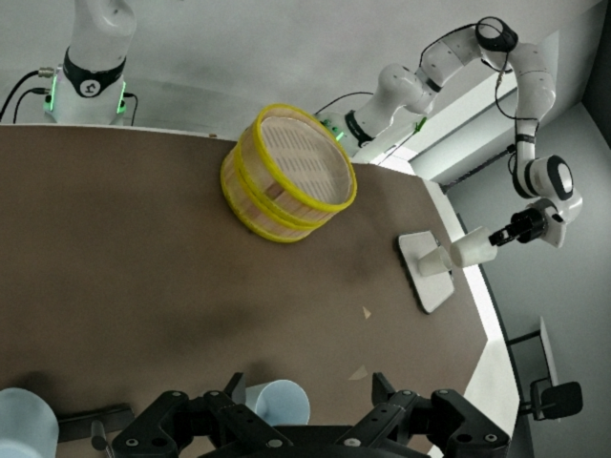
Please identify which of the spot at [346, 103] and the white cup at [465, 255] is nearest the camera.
Looks like the white cup at [465, 255].
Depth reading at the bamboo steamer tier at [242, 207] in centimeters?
Depth: 46.5 cm.
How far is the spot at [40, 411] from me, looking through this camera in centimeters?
It's roughly 14.2 cm from the lens.
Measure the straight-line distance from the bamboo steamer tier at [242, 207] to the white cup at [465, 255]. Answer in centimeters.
Straight line: 42.7 cm.
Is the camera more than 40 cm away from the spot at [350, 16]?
yes
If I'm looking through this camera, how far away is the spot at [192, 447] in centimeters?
Depth: 26.6 cm.
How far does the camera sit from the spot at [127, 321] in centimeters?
Looks like 29.4 cm.
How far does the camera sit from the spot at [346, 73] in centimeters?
Somewhere near 128.8 cm.
